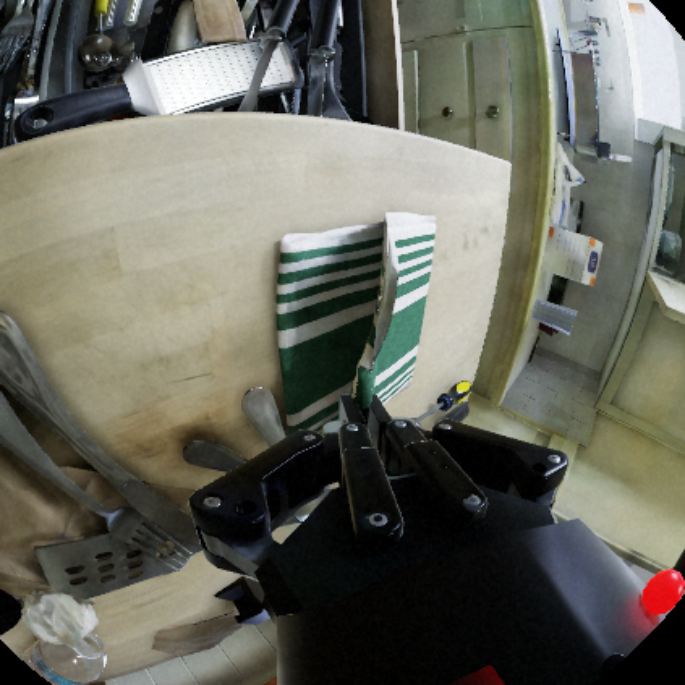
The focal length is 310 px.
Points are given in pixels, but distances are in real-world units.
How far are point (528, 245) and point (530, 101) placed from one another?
1.279 feet

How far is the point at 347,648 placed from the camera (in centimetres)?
3.0

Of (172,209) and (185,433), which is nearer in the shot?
(172,209)

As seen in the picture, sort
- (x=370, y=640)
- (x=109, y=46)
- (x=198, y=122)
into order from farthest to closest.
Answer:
(x=109, y=46), (x=198, y=122), (x=370, y=640)

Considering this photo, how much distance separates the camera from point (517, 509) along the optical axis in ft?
0.240

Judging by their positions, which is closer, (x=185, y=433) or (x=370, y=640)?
(x=370, y=640)

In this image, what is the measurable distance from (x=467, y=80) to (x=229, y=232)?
911mm

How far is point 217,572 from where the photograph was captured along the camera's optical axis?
0.817ft

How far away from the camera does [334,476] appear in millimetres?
116

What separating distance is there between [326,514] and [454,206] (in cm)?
29.1

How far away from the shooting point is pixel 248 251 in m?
0.152

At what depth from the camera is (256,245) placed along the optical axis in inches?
6.07

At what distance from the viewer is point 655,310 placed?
24.67 inches

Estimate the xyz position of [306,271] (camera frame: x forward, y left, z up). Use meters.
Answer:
(0.177, 0.020, 0.041)

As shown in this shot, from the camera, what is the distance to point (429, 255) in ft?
0.853

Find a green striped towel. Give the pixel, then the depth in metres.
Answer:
[327,327], 0.207 metres

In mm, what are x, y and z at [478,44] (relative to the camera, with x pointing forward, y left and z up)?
(518, -394, 791)

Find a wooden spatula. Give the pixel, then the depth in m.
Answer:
(208, 12), 0.140 m

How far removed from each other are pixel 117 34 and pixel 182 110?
12.2 cm
